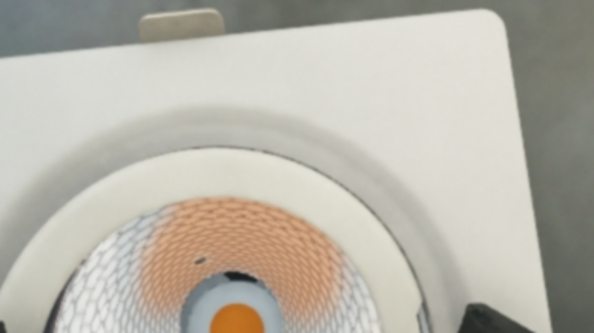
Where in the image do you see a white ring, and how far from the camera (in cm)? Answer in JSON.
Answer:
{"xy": [22, 295], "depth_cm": 9.9}

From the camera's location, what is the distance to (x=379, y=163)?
0.388 feet

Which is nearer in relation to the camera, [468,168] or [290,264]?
[468,168]

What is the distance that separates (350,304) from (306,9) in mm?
126

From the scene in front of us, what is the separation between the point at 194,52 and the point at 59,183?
3.8 centimetres

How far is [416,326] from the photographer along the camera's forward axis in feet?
0.378

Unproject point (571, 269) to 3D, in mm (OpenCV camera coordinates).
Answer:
(101, 38, 215)

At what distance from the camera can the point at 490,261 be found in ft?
0.386

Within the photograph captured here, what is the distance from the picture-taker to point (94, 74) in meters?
0.115

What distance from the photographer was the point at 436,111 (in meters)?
0.120

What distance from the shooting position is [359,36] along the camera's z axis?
0.120 meters

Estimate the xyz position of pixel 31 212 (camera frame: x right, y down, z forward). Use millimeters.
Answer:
(-54, 9, 113)

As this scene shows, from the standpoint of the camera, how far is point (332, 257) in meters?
0.131

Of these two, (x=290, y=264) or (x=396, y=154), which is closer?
(x=396, y=154)

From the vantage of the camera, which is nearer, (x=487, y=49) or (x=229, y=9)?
(x=487, y=49)

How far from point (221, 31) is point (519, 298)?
8.1 cm

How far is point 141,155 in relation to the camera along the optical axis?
117 mm

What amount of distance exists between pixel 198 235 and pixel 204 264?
1.6 cm
